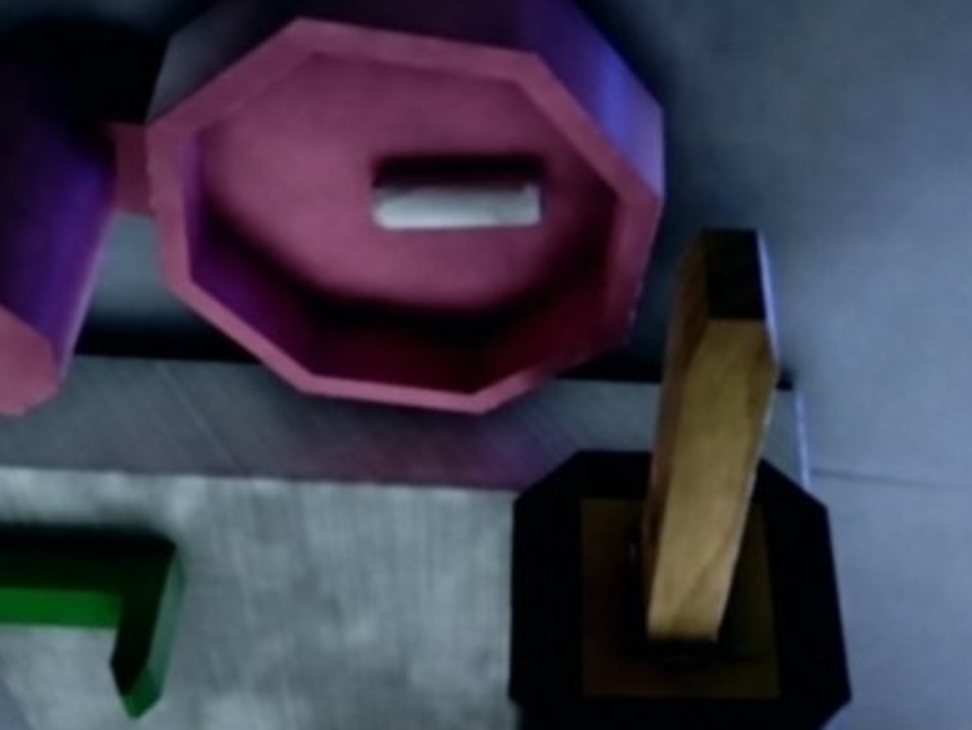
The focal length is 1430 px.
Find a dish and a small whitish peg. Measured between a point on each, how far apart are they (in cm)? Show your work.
Dish: pixel (496, 63), depth ~ 14.3 cm
Small whitish peg: pixel (502, 197), depth ~ 16.6 cm
Offset in the image plane ~ 0.8 cm
Depth offset = 16.6 - 14.3 = 2.3 cm
Straight-line distance = sqrt(offset in the image plane**2 + depth offset**2) = sqrt(0.8**2 + 2.3**2) = 2.4 cm
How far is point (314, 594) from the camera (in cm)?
21.2
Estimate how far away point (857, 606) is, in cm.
25.4
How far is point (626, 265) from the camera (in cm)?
16.5
